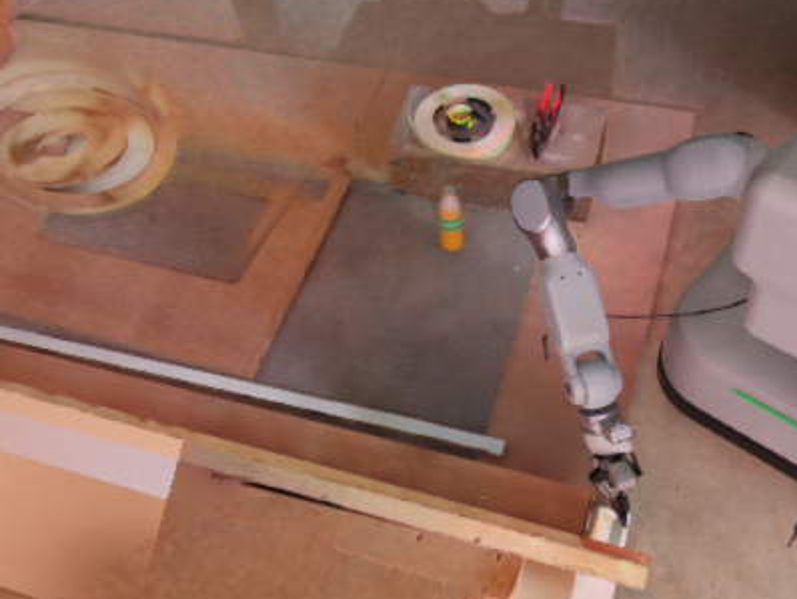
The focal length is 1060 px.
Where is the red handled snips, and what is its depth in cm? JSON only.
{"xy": [545, 131], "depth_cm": 263.8}
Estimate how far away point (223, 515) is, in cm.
204.0
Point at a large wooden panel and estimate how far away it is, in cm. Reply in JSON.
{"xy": [333, 573], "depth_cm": 195.5}
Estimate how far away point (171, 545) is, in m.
2.059
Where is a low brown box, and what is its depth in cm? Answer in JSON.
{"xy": [419, 163], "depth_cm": 272.3}
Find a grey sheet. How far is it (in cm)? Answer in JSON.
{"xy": [393, 349], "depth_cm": 250.7}
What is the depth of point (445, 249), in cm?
268.8
